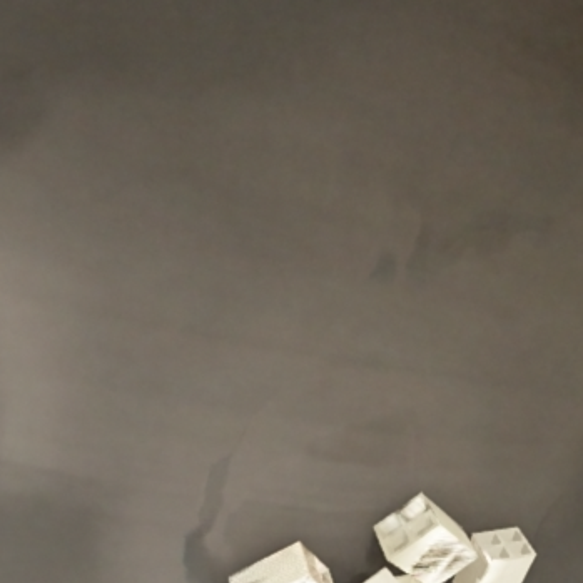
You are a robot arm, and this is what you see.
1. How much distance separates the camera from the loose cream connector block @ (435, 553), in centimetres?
It's 15.0 cm away.
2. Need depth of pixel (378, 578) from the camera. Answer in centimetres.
Depth: 15.4 cm.
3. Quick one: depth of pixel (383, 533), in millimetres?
Roughly 157 mm from the viewpoint.
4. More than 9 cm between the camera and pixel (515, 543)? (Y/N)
Y.
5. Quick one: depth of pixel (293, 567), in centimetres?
Maybe 14.9 cm.
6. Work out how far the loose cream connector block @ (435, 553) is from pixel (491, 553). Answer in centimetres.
Around 2.8 cm.
